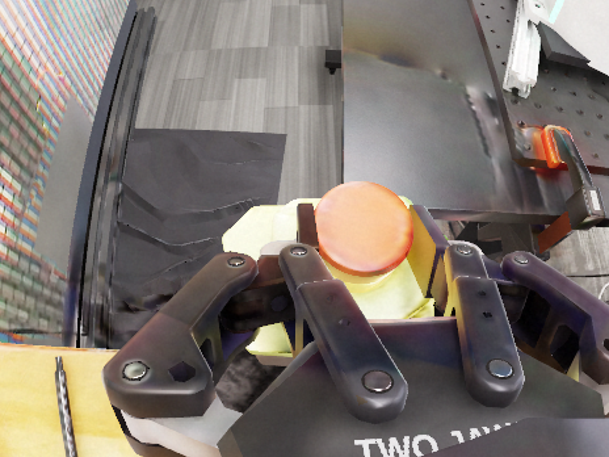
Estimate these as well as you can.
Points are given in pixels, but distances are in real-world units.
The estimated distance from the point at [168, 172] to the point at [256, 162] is 31 centimeters.
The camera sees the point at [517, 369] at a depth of 7 centimeters.
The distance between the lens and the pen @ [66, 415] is 26 centimeters.
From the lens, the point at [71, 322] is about 106 centimeters away.
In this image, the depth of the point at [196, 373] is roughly 8 centimeters.
